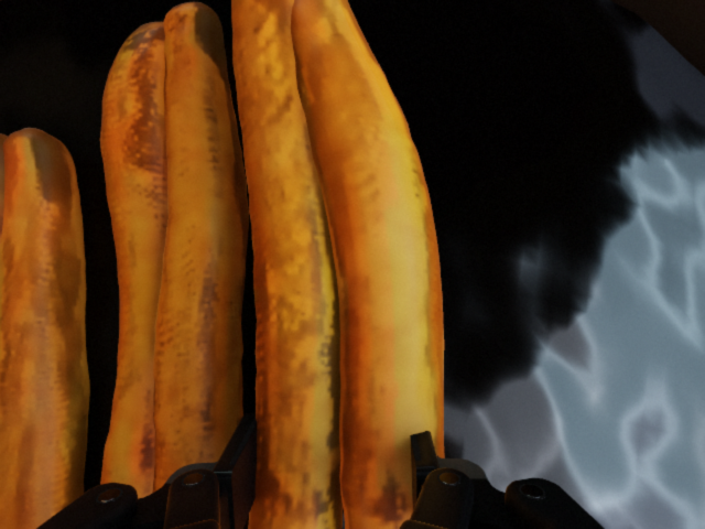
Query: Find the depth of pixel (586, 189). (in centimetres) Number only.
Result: 20
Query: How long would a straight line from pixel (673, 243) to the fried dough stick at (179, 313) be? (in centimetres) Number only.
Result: 21
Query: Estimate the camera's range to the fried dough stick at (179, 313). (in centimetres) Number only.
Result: 17
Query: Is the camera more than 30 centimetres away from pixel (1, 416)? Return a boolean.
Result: False
